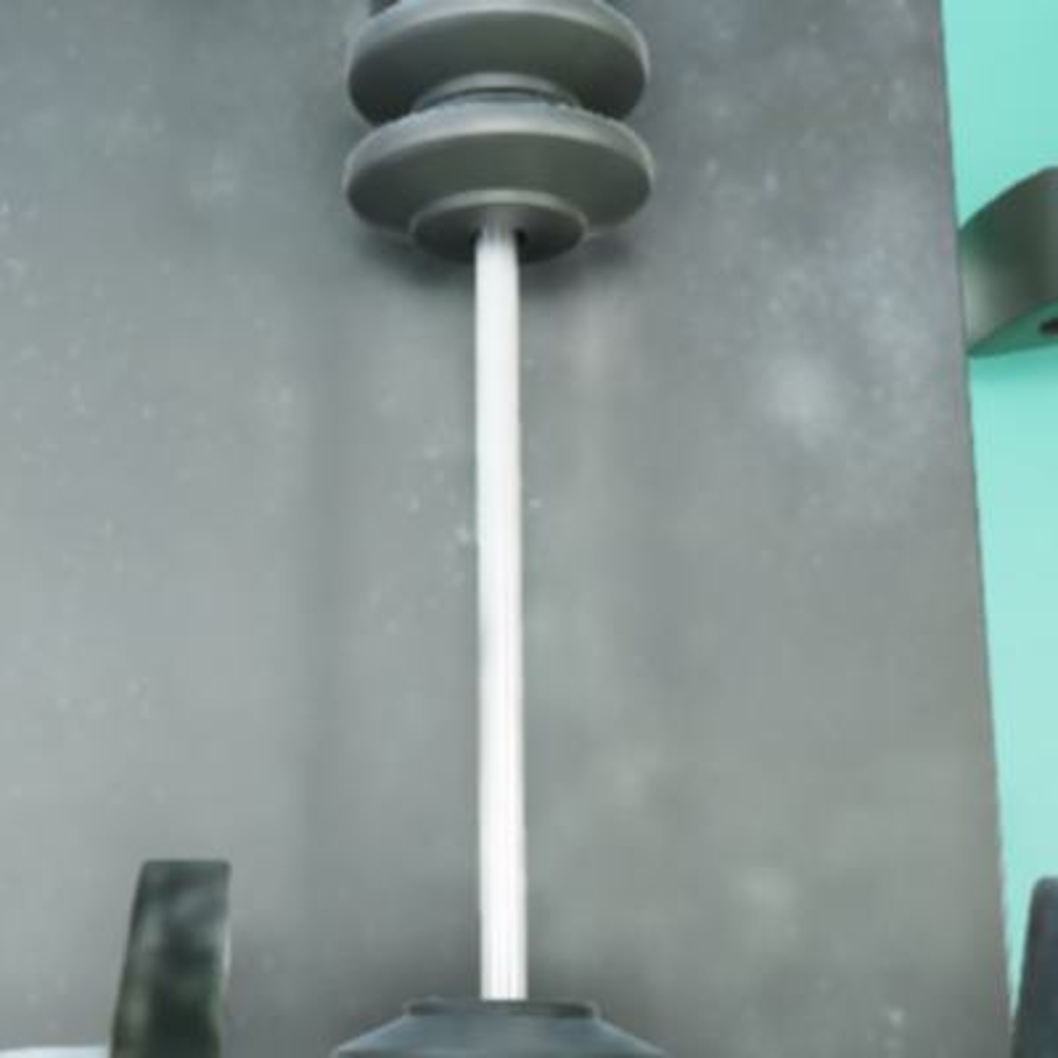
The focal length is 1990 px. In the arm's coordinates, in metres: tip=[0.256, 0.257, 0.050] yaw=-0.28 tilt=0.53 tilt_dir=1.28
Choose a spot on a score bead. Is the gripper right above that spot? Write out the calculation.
Score bead: at (474, 173)
Spot straight below the gripper: (537, 960)
Offset right in the image ~ -0.010 m
Offset up in the image ~ 0.075 m
Image right, in the arm's axes = (cos(yaw), sin(yaw)) = (cos(-0.28), sin(-0.28)) = (0.961, -0.276)
Image up, in the arm's axes = (-sin(yaw), cos(yaw)) = (0.276, 0.961)
Move = offset right * image right + offset up * image up = -0.010 * (0.961, -0.276) + 0.075 * (0.276, 0.961) = (0.011, 0.075) m
Target = tip + move = (0.256, 0.257) + (0.011, 0.075) = (0.267, 0.332) m
Distance to move = sqrt(0.011**2 + 0.075**2) = 0.076 m
Lined up (within 0.02 m)? 0.076 >= 0.02, so no
